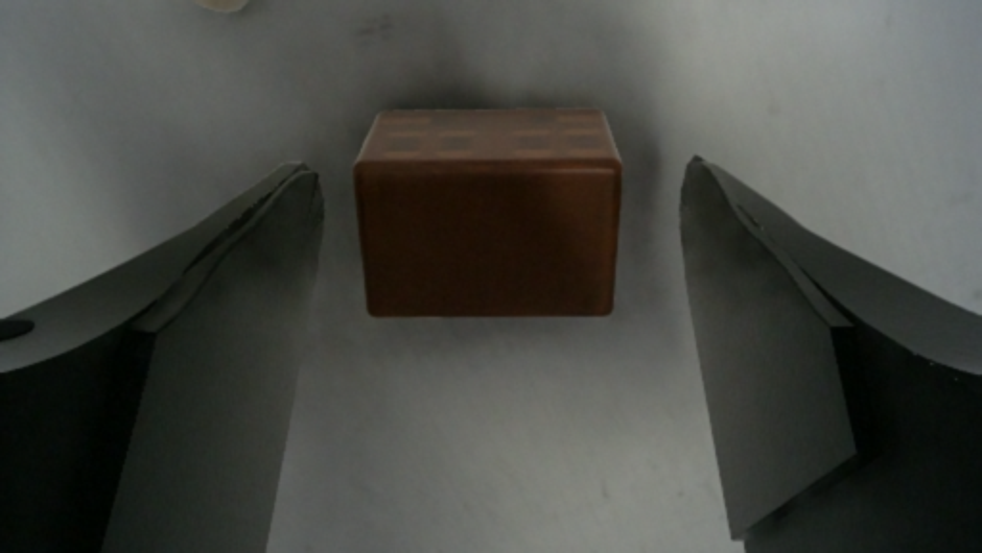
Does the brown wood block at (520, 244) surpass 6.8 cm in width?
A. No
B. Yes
A
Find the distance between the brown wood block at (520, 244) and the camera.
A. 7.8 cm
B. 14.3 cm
B
